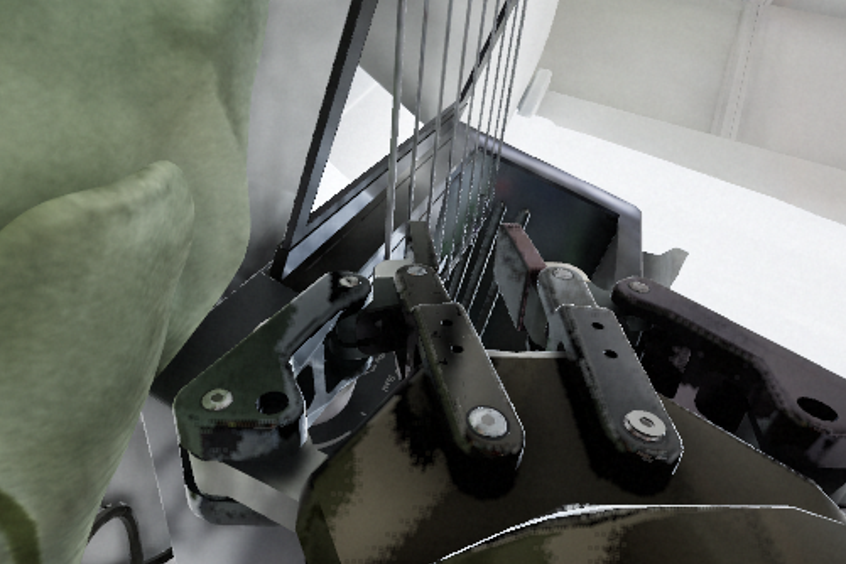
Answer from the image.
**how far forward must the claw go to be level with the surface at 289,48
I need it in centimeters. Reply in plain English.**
Depth-wise, along the approach, the surface at 289,48 lies in front of the fingers by 6.8 centimeters.

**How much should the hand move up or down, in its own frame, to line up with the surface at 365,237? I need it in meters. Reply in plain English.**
For the arm to point straight at the surface at 365,237, its up/down shift in the end effector's frame is 0.033 meters down.

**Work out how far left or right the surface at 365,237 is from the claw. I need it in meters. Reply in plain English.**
The side-to-side move that centers the gripper on the surface at 365,237 is 0.039 meters left.

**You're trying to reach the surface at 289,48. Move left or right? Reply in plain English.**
Relative to the gripper, the surface at 289,48 is on the left.

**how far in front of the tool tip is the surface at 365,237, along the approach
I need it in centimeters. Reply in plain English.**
The surface at 365,237 lies ahead of the gripper tips, along the gripper axis, by 7.9 centimeters.

